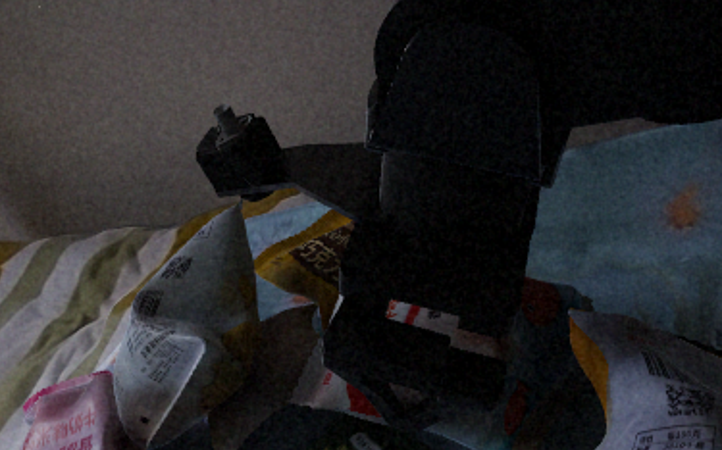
**Question:** Tell me the distance from the viewpoint to the pale snack bag at <180, 366>.
**Answer:** It's 0.343 meters away.

**Question:** i need the depth for the spot at pixel <409, 291>
**Answer:** Maybe 0.254 meters.

**Question:** What is the distance between the camera and the spot at pixel <376, 158>?
**Answer:** Its depth is about 0.298 meters.

**Question:** camera to the spot at pixel <549, 74> longer than camera to the spot at pixel <25, 377>?
**Answer:** No.

**Question:** Can you measure the spot at pixel <409, 291> to the pale snack bag at <180, 366>?
**Answer:** approx 0.144 meters

**Question:** What's the as-the-crow-flies distance from the spot at pixel <449, 8> to the spot at pixel <549, 74>?
**Answer:** About 0.034 meters.

